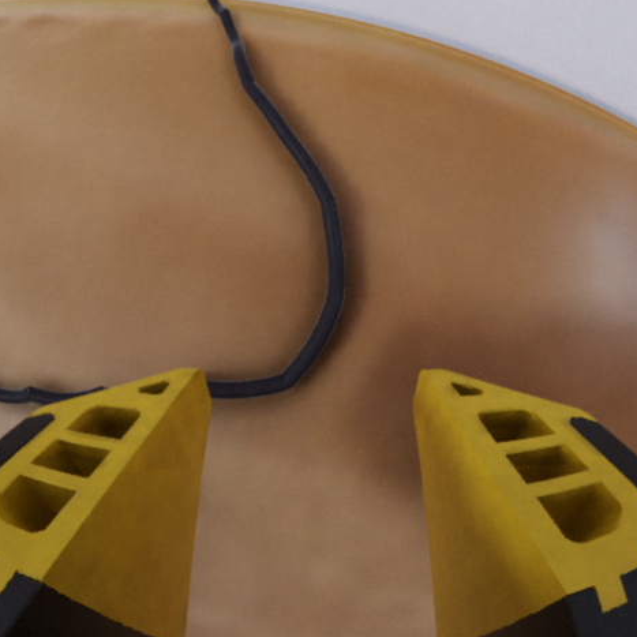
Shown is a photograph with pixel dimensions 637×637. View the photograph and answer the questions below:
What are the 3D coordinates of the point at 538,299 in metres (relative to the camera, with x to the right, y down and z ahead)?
(0.088, -0.005, 0.149)

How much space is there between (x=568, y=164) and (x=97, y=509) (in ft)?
0.69

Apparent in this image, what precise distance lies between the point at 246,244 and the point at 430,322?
0.07 meters

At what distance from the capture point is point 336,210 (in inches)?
5.67

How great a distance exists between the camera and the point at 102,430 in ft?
0.23

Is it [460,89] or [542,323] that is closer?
[542,323]

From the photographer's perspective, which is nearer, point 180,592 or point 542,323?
point 180,592

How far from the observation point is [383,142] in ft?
0.53

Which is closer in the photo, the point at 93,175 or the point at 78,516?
the point at 78,516

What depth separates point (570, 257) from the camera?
0.499ft

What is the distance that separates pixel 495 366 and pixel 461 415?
8.7 cm

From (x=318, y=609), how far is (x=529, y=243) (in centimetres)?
16.6

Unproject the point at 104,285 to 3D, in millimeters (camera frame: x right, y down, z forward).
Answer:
(-87, -11, 150)

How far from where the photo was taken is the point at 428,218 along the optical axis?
0.15 metres

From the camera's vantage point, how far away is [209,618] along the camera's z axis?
126 mm

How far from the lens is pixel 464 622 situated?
56 millimetres

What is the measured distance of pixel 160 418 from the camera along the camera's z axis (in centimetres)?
6.7
